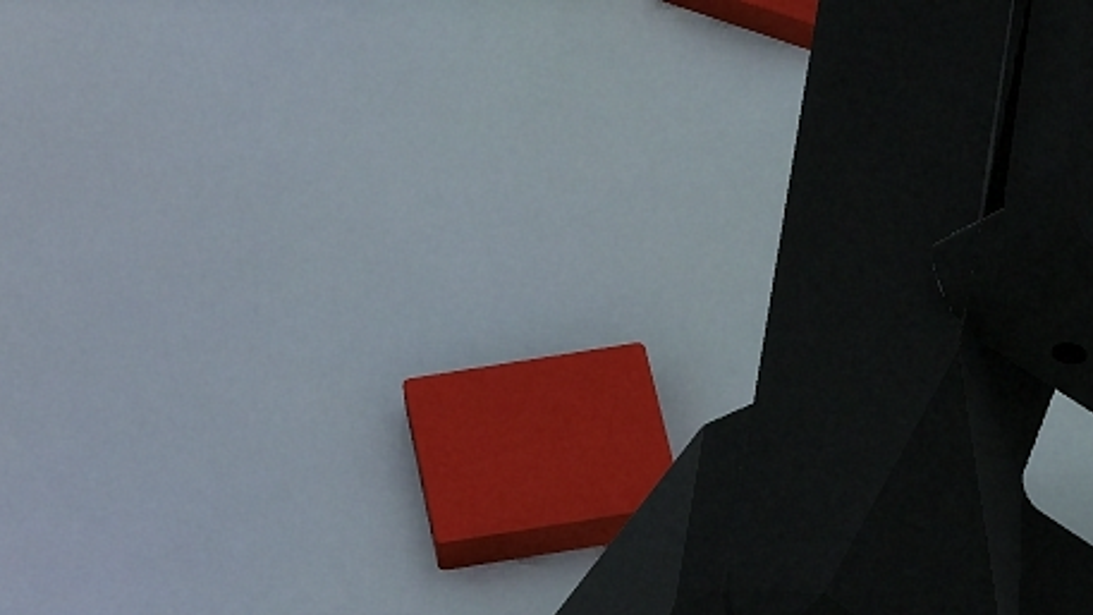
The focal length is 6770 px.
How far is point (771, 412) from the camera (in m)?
0.45
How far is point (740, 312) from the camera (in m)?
0.72
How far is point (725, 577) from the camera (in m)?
0.45
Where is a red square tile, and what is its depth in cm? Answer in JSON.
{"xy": [568, 467], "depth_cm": 69.8}
